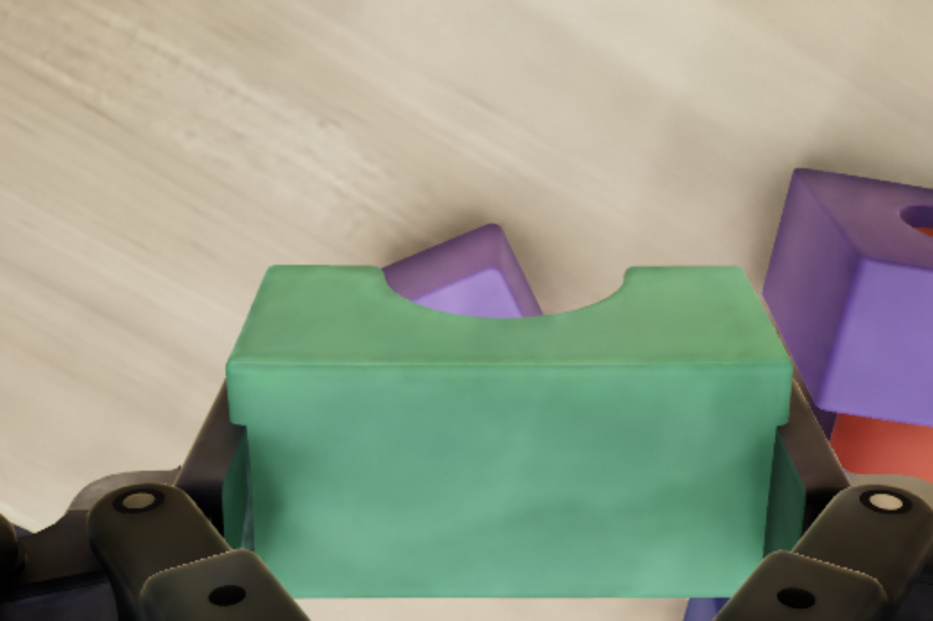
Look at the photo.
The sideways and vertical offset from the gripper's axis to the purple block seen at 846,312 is 7.4 centimetres to the right and 1.4 centimetres down.
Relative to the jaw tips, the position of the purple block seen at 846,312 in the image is higher.
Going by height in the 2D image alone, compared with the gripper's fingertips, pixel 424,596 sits lower.
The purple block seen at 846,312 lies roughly 10.9 centimetres from the fingertips.
